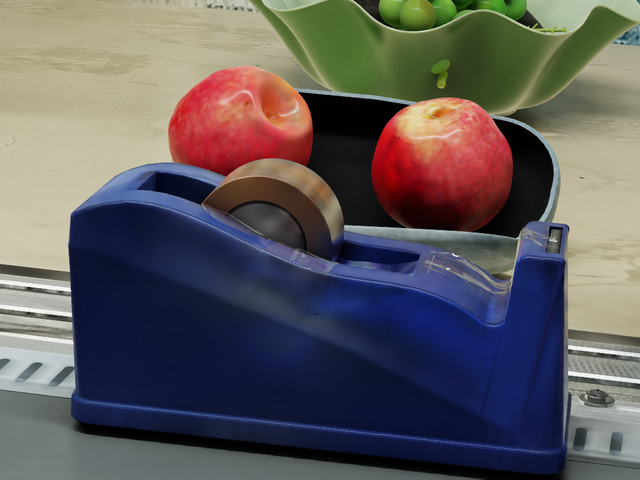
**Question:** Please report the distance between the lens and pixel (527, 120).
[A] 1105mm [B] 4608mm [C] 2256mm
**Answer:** [A] 1105mm

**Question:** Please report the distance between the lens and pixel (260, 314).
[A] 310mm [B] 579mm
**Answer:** [B] 579mm

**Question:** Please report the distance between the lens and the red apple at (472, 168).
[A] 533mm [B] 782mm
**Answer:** [B] 782mm

